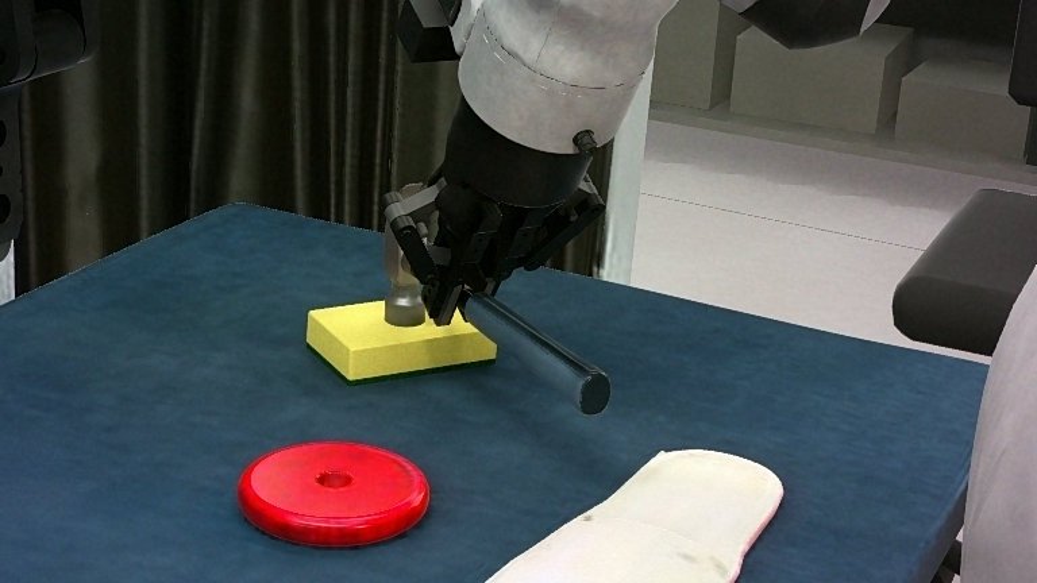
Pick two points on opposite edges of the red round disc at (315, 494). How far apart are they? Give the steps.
Physical size ≈ 9.5 cm
Opposite edges: (237, 494), (429, 494)
Size in pixels = 429 - 237 = 192 px
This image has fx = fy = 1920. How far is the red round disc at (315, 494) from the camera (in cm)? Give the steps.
Depth = focal length · physical size / size in pixels = 1920 · 9.5 / 192 = 95.0 cm
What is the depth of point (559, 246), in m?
1.07
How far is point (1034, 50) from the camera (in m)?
2.18
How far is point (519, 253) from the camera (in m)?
1.05
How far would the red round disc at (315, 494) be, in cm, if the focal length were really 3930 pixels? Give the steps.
Depth = focal length · physical size / size in pixels = 3930 · 9.5 / 192 = 194.5 cm
